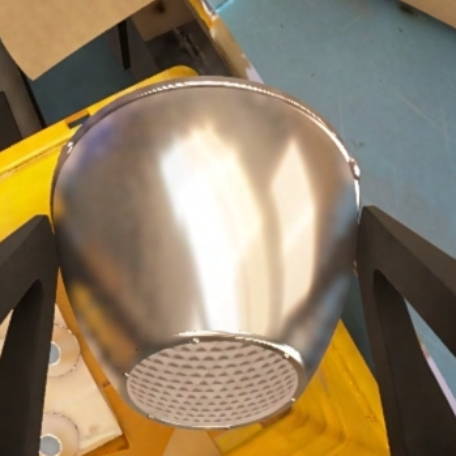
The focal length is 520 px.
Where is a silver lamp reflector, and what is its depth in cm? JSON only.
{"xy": [190, 263], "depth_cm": 7.6}
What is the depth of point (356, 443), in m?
0.458
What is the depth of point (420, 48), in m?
0.353
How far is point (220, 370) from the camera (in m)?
0.113
